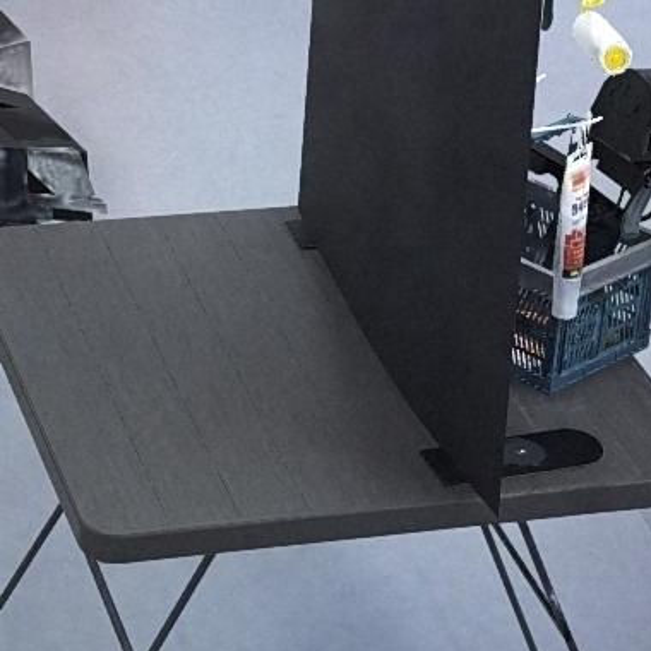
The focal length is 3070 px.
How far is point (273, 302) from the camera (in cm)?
385.4
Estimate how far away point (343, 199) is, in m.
3.849
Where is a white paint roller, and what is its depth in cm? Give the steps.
Position in the image: (614, 57)
Endpoints: (581, 47), (613, 30)
Size in pixels = sqrt((613 - 581)^2 + (47 - 30)^2) = 36 px
Actual size ≈ 4.0 cm
Distance = focal length * actual size / size in pixels = 3070 * 4.0 / 36 = 341.1 cm
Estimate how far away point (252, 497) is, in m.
3.437
